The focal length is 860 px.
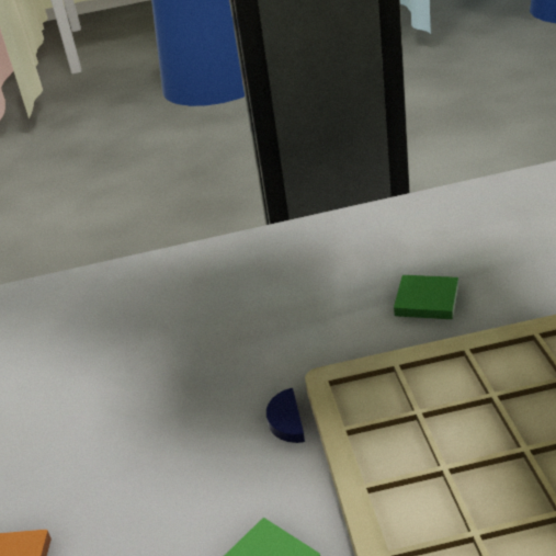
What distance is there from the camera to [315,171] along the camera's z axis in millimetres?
830

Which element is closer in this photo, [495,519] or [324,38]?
[495,519]

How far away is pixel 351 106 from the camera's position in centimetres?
79.6

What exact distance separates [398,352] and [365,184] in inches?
19.63

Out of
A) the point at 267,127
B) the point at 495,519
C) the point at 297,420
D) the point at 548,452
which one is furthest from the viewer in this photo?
the point at 267,127

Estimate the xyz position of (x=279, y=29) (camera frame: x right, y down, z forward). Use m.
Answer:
(0.001, -0.218, 0.749)

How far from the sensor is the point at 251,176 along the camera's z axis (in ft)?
7.01

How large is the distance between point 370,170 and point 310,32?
0.15m

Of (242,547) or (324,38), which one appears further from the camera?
(324,38)

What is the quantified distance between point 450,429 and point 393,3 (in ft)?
1.70

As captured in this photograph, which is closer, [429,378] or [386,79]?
[429,378]

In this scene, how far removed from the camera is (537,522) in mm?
283

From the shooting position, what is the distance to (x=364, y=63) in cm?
77.4

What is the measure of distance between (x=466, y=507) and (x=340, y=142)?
1.837 ft

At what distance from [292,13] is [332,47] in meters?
0.05

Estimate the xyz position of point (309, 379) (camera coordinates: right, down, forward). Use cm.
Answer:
(1.3, 4.2, 35.5)

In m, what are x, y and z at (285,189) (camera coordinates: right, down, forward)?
(0.007, -0.087, 0.837)

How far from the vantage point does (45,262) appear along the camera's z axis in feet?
6.32

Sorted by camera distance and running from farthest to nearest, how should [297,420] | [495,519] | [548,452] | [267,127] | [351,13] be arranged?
[267,127], [351,13], [297,420], [548,452], [495,519]

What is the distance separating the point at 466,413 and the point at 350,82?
50.7 cm

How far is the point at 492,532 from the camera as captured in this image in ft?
0.93

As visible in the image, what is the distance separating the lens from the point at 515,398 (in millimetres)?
335

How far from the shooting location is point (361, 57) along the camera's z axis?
0.77 meters
